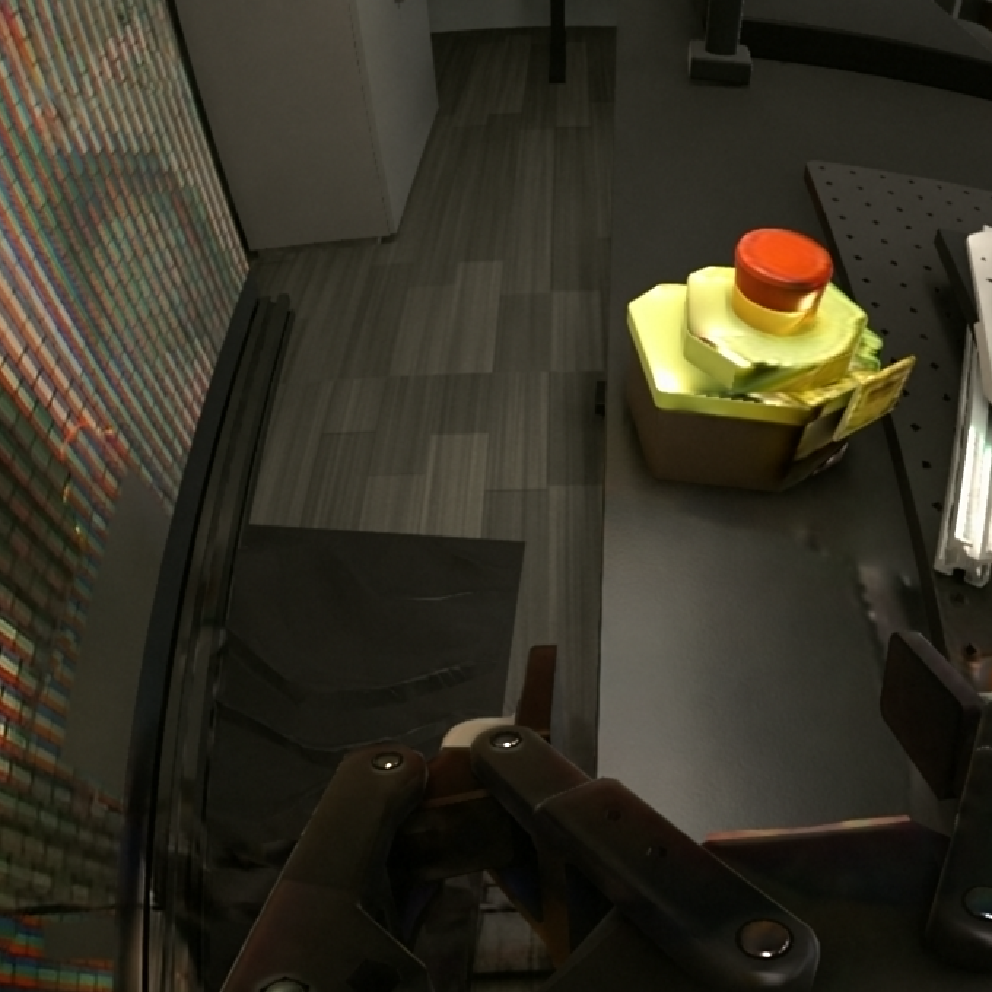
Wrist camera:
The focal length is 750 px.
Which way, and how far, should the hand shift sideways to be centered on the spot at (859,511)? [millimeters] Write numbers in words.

One hundred millimetres to the right.

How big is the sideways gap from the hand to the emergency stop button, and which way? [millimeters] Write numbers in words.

Forty-eight millimetres to the right.

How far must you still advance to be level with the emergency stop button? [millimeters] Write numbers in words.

One hundred forty-six millimetres.

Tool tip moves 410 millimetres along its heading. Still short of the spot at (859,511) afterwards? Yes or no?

No.

